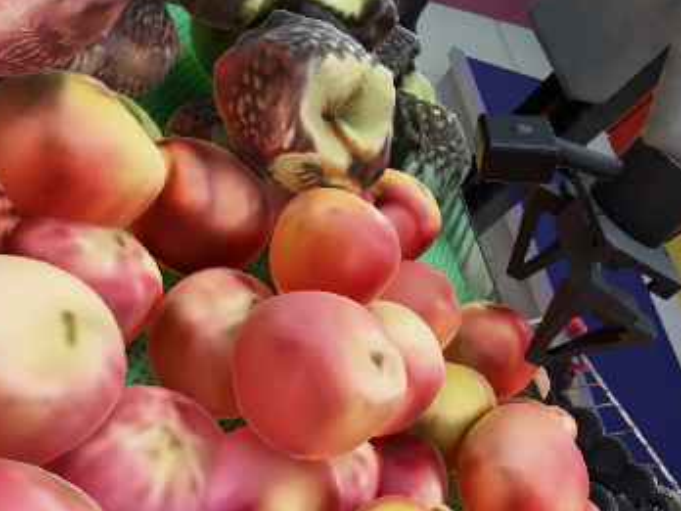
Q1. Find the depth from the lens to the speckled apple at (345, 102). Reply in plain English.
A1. The speckled apple at (345, 102) lies at roughly 30.9 centimetres from the camera.

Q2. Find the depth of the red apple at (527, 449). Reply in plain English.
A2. The red apple at (527, 449) lies at roughly 28.4 centimetres from the camera.

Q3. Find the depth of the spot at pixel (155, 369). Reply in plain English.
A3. The spot at pixel (155, 369) lies at roughly 28.8 centimetres from the camera.

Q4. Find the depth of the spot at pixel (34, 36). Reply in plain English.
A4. The spot at pixel (34, 36) lies at roughly 23.2 centimetres from the camera.

